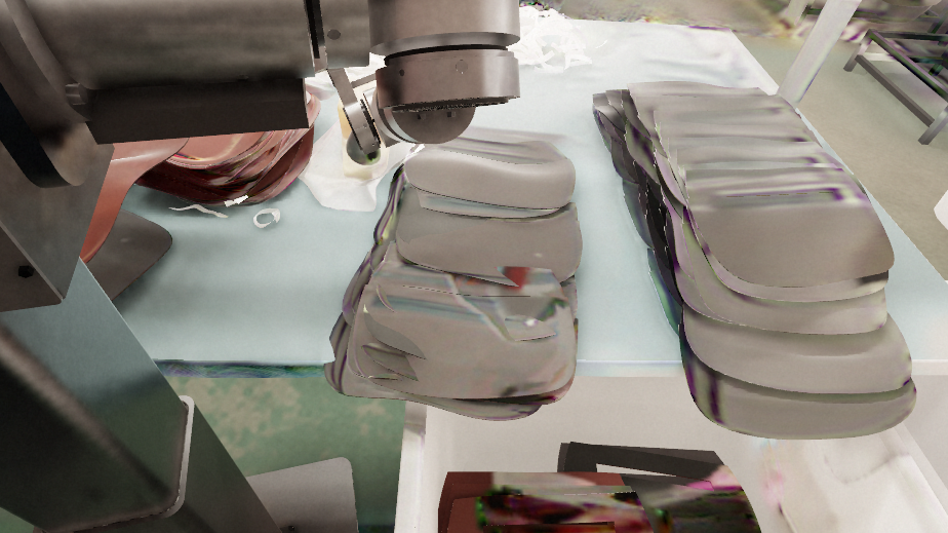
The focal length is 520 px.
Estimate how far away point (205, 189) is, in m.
0.899
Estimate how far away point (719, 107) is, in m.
1.015
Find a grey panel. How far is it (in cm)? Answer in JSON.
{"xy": [476, 338], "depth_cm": 73.5}
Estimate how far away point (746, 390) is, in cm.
73.7
